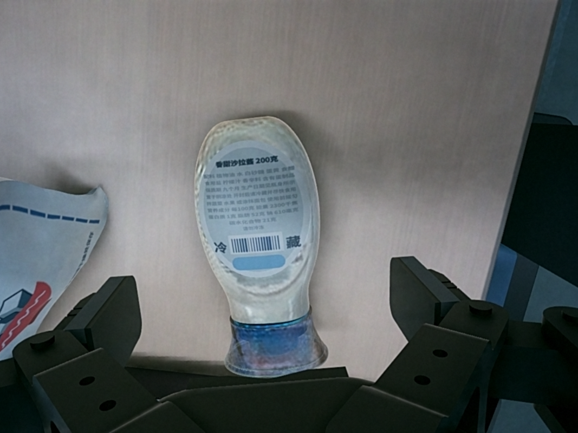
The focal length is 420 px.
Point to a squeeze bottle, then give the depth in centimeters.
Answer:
[267, 212], 22.5 centimeters

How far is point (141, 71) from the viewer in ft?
0.808

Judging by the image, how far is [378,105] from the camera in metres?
0.258

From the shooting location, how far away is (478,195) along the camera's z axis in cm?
27.5

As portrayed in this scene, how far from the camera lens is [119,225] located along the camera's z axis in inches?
10.57

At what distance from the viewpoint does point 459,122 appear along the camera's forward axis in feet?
0.863

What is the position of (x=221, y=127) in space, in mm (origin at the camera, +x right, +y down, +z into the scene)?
(-36, -48, 228)

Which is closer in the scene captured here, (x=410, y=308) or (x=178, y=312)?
(x=410, y=308)

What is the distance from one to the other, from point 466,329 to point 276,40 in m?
0.205

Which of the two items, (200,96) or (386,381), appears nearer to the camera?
(386,381)

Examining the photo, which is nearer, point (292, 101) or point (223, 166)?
point (223, 166)

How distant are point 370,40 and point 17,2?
20.1 cm

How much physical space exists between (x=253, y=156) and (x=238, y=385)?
6.17 inches

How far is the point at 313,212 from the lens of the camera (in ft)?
0.767

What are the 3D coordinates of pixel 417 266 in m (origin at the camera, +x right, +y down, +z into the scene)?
(0.039, 0.015, 0.130)

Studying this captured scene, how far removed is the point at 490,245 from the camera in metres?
0.285

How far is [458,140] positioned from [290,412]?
236mm

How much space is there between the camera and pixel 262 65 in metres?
0.249
